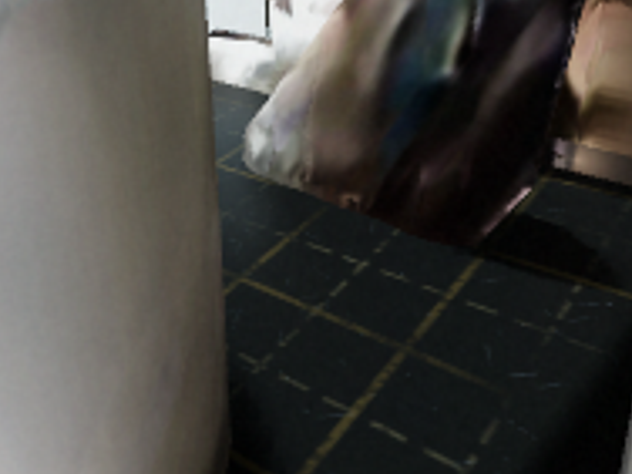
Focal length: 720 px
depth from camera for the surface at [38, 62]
0.069 metres from the camera.

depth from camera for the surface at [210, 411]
0.133 metres from the camera.

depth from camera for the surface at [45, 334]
0.084 metres from the camera.

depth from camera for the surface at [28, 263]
0.078 metres from the camera.

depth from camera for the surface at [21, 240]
0.076 metres from the camera.

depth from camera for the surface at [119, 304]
0.093 metres from the camera.

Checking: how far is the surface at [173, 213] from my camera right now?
It's about 0.100 metres away.

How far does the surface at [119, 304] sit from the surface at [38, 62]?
Best guess: 0.036 metres.

